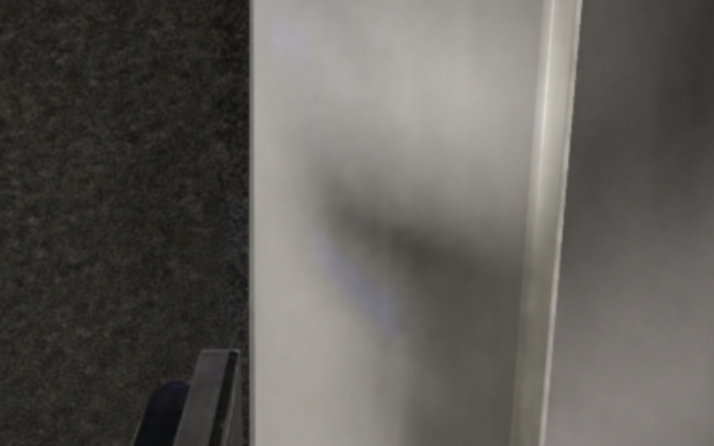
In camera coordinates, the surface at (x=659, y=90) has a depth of 36.8 centimeters.
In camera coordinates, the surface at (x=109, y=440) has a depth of 108.0 centimeters.
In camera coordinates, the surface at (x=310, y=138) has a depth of 28.0 centimeters.
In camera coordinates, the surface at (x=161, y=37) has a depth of 97.5 centimeters.
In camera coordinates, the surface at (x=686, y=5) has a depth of 36.3 centimeters.
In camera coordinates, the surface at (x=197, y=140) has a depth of 102.7 centimeters.
